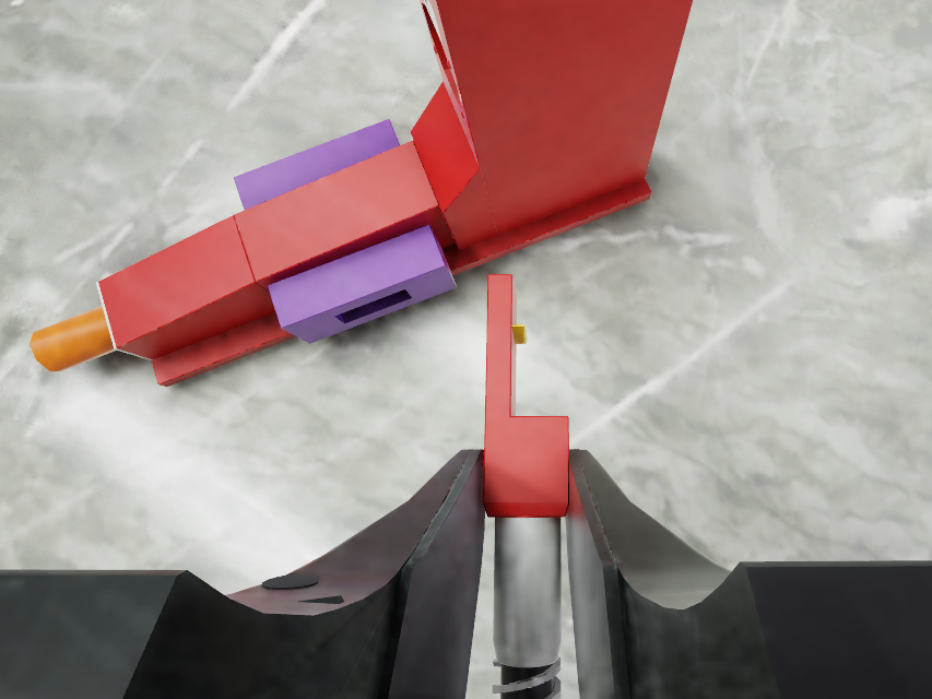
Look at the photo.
[request] What's the biggest dimension of the purple block?
[reply] approximately 5.5 centimetres
[request] depth of the orange rod
[reply] approximately 21.0 centimetres
[request] How far off is the orange rod at (73, 333) from the purple block at (331, 308)?
[reply] approximately 8.6 centimetres
